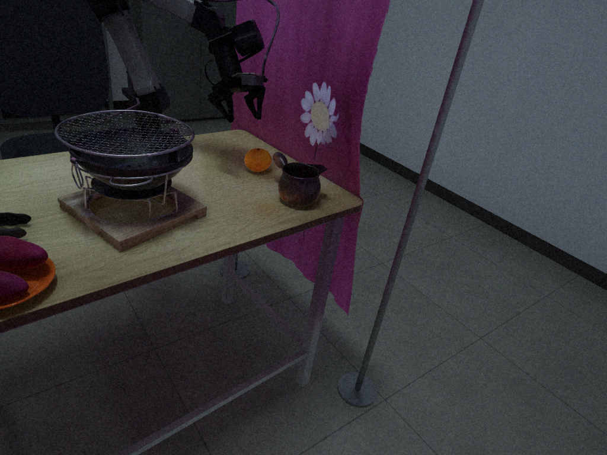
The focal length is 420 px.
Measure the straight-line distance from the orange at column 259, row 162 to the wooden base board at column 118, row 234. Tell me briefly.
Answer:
Straight line: 0.467 m.
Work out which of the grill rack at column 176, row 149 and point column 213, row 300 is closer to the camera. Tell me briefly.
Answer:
Going with the grill rack at column 176, row 149.
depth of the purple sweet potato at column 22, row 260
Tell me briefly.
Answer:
Roughly 0.680 m from the viewpoint.
